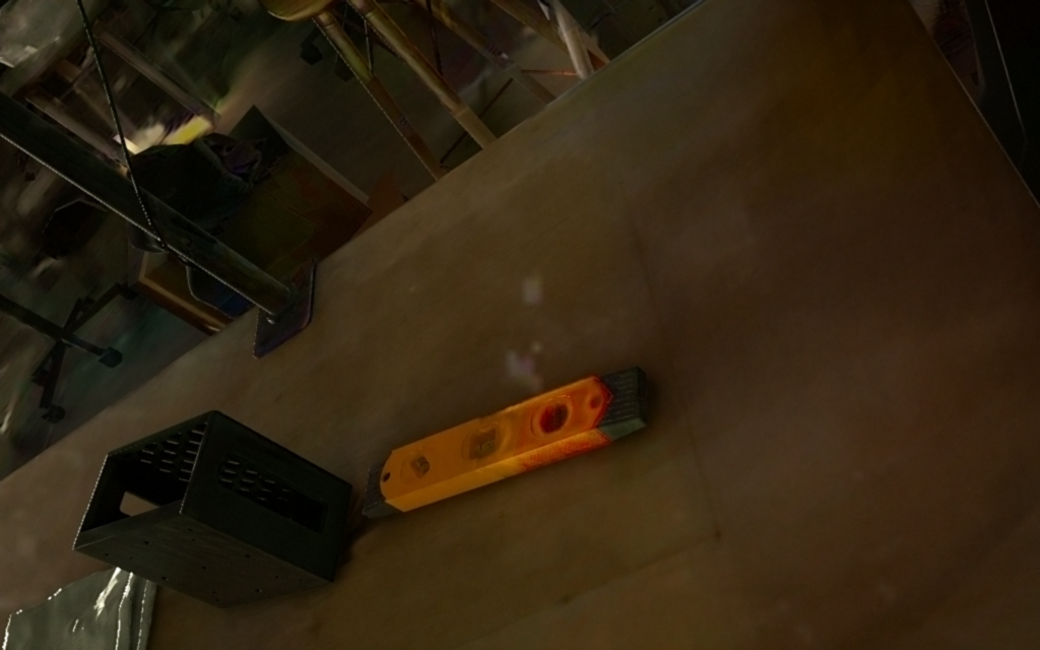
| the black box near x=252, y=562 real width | 19.4 centimetres |
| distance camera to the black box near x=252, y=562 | 70.7 centimetres |
